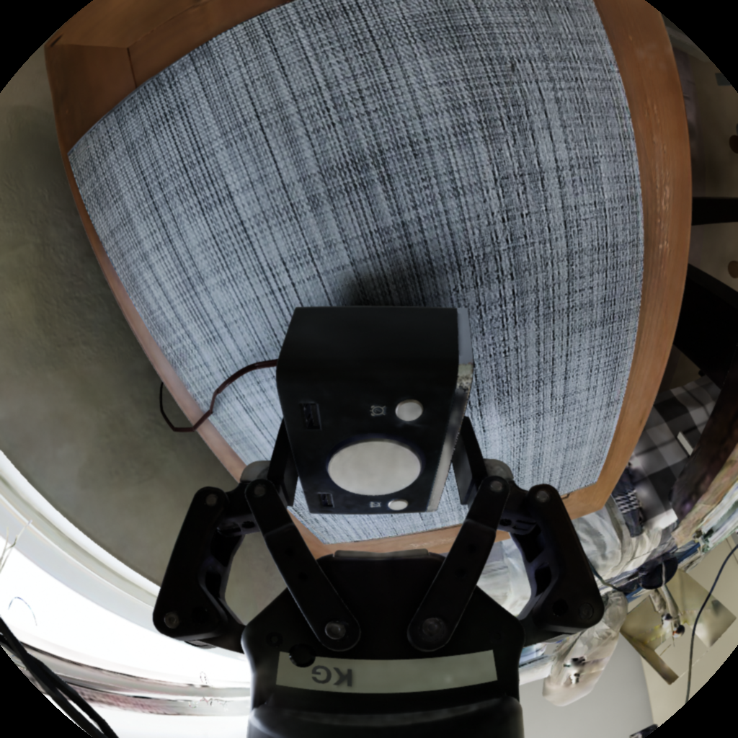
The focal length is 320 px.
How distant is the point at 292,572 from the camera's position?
0.249ft

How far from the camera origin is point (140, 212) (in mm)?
134

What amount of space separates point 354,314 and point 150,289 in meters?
0.135

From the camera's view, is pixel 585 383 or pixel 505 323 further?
pixel 585 383

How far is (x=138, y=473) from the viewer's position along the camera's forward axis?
234 millimetres

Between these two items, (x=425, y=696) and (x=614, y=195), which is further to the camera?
(x=614, y=195)

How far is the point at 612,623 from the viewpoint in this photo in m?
0.540

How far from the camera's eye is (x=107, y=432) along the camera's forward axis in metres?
0.210

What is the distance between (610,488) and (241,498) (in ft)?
1.356

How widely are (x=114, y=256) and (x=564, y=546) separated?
0.270 metres

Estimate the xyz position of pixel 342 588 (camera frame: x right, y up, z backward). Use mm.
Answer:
(-8, -65, -78)

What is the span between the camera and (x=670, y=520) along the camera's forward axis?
1.312 feet

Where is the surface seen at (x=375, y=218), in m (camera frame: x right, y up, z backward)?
(0.003, 0.075, -0.147)

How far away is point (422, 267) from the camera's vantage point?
161 millimetres

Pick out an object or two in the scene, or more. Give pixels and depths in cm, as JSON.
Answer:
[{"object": "power cord", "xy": [257, 367], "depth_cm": 17.3}, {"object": "small black box", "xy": [375, 437], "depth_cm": 12.0}]

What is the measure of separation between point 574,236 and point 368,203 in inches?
4.64

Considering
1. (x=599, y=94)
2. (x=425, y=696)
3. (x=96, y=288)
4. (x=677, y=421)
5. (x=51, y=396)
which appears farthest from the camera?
(x=677, y=421)

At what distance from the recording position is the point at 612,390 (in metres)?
0.206
